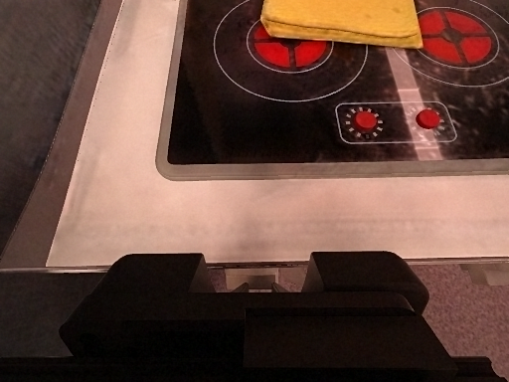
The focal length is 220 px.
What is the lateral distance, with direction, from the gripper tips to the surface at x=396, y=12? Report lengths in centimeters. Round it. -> 9 cm right
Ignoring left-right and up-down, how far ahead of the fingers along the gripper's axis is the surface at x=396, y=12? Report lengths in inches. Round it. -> 3 in
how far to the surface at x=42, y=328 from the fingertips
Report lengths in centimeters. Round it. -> 20 cm
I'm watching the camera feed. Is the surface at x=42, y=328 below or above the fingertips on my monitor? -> below
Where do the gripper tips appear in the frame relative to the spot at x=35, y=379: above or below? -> above
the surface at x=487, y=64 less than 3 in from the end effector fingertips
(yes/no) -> no
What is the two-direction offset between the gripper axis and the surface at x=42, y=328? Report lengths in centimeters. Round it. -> 19 cm left and 6 cm down
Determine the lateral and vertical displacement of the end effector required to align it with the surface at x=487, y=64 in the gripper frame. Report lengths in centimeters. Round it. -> 15 cm right and 14 cm up
